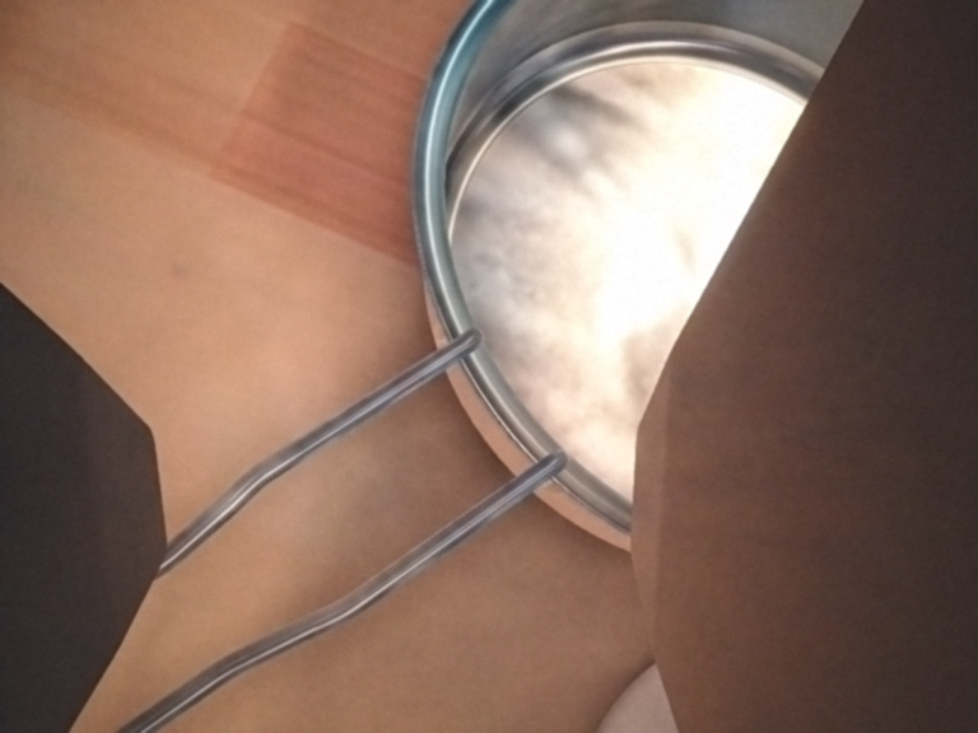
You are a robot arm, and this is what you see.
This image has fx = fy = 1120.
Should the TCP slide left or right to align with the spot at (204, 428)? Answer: left
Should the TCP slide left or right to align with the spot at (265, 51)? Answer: left
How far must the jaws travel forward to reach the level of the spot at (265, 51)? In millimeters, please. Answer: ~94 mm
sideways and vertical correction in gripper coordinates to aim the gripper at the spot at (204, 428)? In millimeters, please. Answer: left 31 mm / down 21 mm
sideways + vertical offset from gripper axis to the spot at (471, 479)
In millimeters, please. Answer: right 5 mm / down 30 mm
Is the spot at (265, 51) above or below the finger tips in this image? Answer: above
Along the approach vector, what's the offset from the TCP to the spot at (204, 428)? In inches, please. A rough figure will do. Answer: ~2 in
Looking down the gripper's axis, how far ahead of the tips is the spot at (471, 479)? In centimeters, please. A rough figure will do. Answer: ~6 cm
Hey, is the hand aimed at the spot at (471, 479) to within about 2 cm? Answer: no
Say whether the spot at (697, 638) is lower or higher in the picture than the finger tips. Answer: lower
